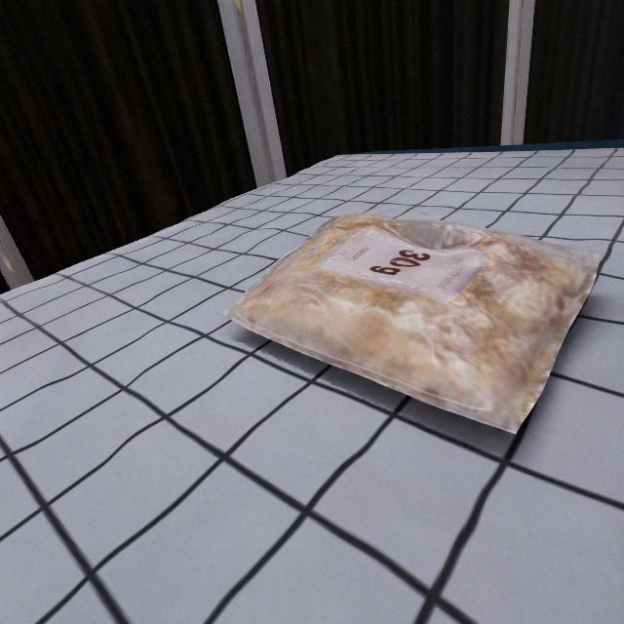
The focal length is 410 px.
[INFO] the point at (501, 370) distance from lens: 0.140 metres
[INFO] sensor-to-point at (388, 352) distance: 0.155 metres
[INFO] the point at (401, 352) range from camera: 0.153 metres
